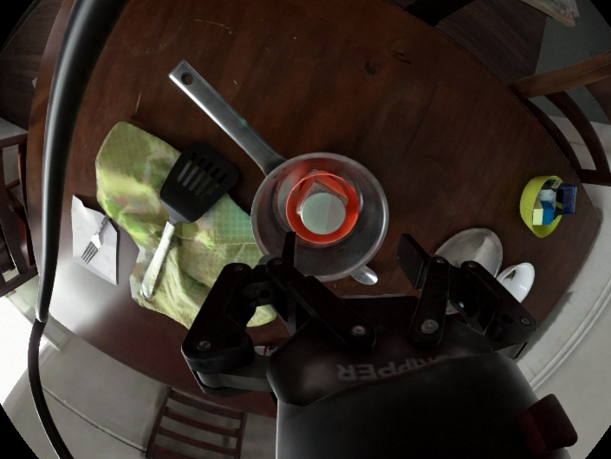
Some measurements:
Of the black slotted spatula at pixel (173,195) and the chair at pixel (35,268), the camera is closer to the black slotted spatula.
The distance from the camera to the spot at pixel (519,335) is 67 mm.
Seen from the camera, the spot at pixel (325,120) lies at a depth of 300 mm.
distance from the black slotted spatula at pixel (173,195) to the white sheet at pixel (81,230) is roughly 301 mm
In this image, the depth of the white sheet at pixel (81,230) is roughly 361 mm.
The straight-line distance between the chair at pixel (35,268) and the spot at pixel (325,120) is 888 mm.
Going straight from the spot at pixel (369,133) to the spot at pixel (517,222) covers 350 mm.
